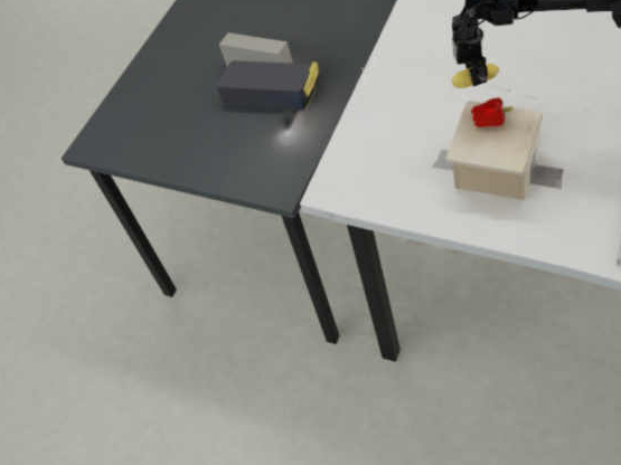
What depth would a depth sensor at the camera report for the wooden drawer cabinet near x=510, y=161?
Roughly 5.3 ft
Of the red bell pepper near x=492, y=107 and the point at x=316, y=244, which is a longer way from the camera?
The point at x=316, y=244
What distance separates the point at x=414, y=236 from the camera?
Roughly 5.6 ft
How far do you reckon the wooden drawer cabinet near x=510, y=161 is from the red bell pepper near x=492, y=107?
Roughly 0.4 ft
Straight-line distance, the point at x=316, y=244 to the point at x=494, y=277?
Roughly 1.8 ft
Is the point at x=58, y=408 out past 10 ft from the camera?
No
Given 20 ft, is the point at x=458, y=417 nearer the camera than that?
Yes
